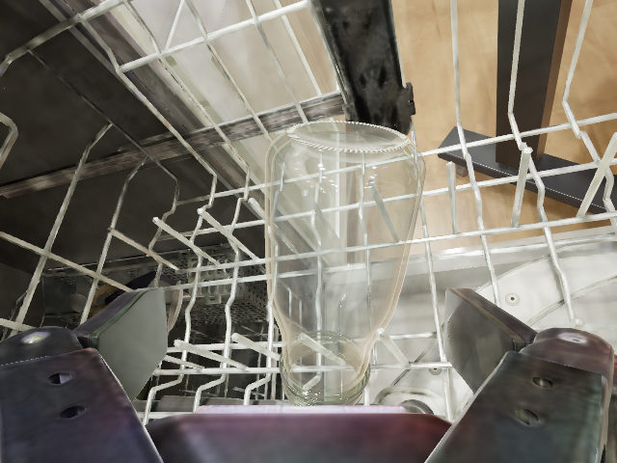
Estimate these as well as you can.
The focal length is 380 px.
Lining up with the dishwasher rack at (x=371, y=37) — what's the left/right and up/down move for the gripper? No need to be exact. Say it as you would aloud. five centimetres to the right / fourteen centimetres up
State the lateral offset of the spot at (x=356, y=80) with respect to the gripper tips. No need to be exact. Say it as you would aloud. four centimetres to the right
Distance of the clear glass container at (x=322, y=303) from the gripper fingertips? No need to be exact. Say it as you would aloud. five centimetres
the move, not forward, that aims the claw at the spot at (x=130, y=44)? No need to be exact. Say it as you would aloud. sixteen centimetres to the left / sixteen centimetres up
up or down, tool frame, gripper line to the spot at (x=356, y=80), how far
No need to be exact. Say it as you would aloud. twelve centimetres up
Left or right: which way must the jaws travel to line up with the spot at (x=431, y=393)? right
up or down, tool frame, gripper line to the spot at (x=431, y=393), how far
No need to be exact. Say it as you would aloud. ten centimetres down
